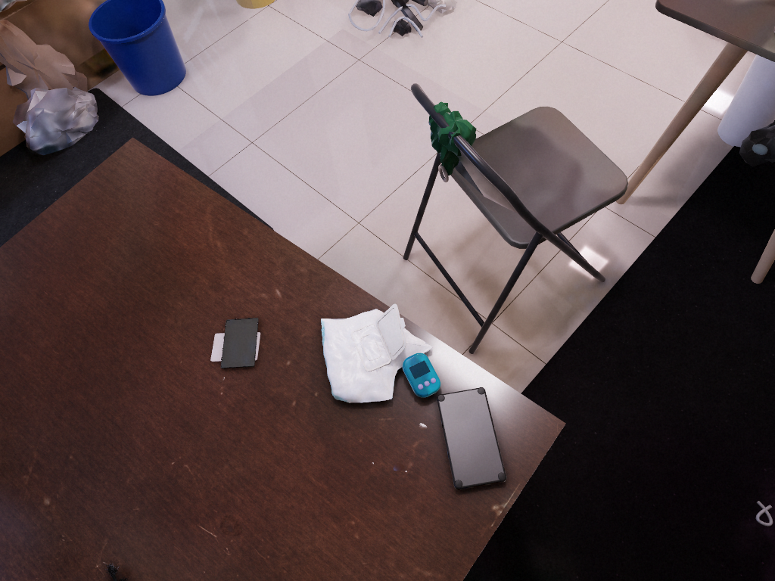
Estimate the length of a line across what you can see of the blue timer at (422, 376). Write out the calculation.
Real span ≈ 7.4 cm
Endpoints: (411, 355), (431, 394)
Span in pixels = sqrt((431 - 411)^2 + (394 - 355)^2) = 44 px
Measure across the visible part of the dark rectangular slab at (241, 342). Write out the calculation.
Real span ≈ 6.3 cm
Endpoints: (223, 341), (256, 344)
Span in pixels = sqrt((256 - 223)^2 + (344 - 341)^2) = 33 px
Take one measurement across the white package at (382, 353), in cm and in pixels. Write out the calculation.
Real span ≈ 18.3 cm
Endpoints: (326, 365), (429, 344)
Span in pixels = sqrt((429 - 326)^2 + (365 - 344)^2) = 105 px
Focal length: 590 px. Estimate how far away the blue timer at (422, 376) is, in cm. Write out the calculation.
Distance = focal length * real span / span in pixels = 590 * 7.4 / 44 = 99.2 cm
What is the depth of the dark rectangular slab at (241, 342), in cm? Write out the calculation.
Distance = focal length * real span / span in pixels = 590 * 6.3 / 33 = 112.6 cm
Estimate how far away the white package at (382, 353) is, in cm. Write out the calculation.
Distance = focal length * real span / span in pixels = 590 * 18.3 / 105 = 102.8 cm
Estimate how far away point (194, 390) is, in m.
1.040
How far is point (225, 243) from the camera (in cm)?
119.1
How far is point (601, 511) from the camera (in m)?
1.564
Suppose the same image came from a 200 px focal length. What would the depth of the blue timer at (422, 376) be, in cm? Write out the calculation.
Distance = focal length * real span / span in pixels = 200 * 7.4 / 44 = 33.6 cm
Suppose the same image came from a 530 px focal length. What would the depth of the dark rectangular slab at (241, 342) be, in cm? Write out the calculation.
Distance = focal length * real span / span in pixels = 530 * 6.3 / 33 = 101.2 cm
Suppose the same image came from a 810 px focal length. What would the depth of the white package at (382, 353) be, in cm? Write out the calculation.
Distance = focal length * real span / span in pixels = 810 * 18.3 / 105 = 141.2 cm
